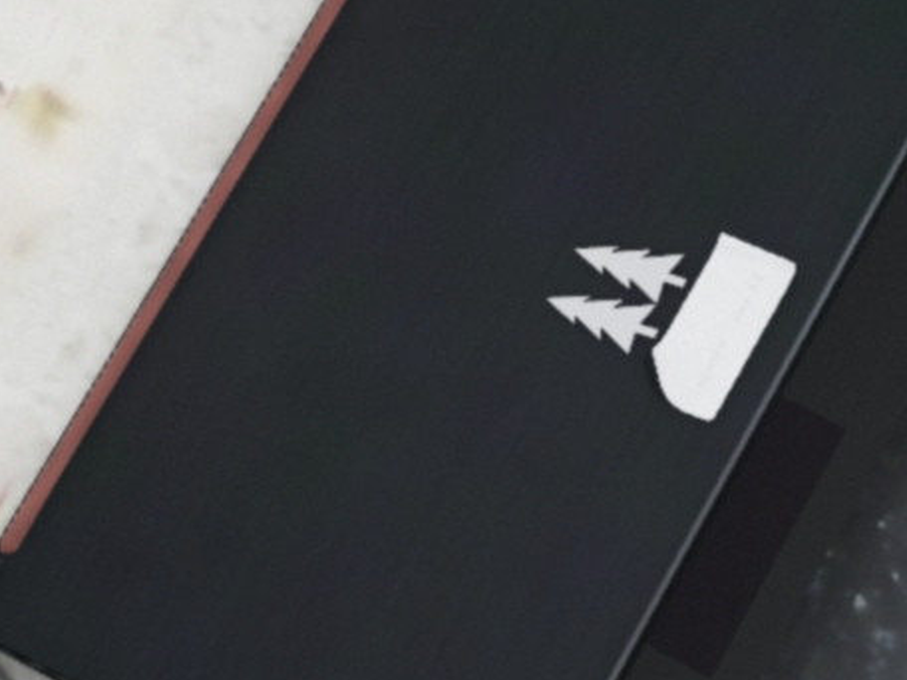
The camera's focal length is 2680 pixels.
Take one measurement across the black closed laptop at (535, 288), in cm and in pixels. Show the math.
Real span ≈ 26.5 cm
Edges: (244, 129), (870, 471)
Span in the image = √((870 - 244)² + (471 - 129)²) = 713 px
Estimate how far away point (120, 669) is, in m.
0.924
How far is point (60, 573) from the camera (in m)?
0.955
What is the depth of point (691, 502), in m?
0.847
